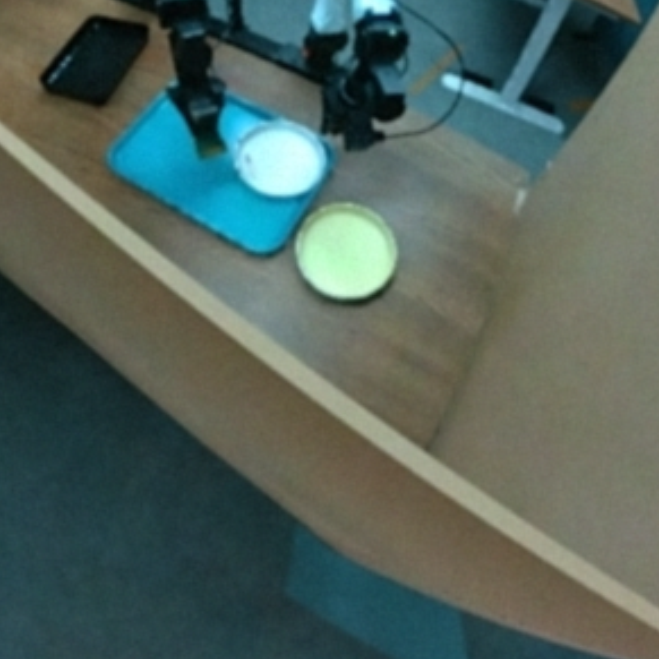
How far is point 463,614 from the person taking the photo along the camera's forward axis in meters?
1.50

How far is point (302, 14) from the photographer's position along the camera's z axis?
2.12m

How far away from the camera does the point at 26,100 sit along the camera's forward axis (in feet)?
3.02

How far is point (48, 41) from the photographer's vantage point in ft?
3.21

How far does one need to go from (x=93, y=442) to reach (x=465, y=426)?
112.9 cm

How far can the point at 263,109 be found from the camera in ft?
3.28

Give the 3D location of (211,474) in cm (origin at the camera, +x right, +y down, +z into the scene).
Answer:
(-32.8, 44.9, 148.3)

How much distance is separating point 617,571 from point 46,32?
4.844 ft

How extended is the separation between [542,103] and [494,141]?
1.349 ft

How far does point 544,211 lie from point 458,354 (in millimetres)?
305

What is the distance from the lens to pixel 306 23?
2104 millimetres

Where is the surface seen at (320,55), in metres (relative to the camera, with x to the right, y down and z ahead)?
(0.001, -0.587, 0.992)

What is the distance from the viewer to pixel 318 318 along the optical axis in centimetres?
91.0

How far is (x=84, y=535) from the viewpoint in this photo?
4.418 feet

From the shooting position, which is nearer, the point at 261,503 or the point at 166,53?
the point at 166,53

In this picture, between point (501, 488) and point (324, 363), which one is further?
point (324, 363)

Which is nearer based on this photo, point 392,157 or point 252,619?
point 392,157
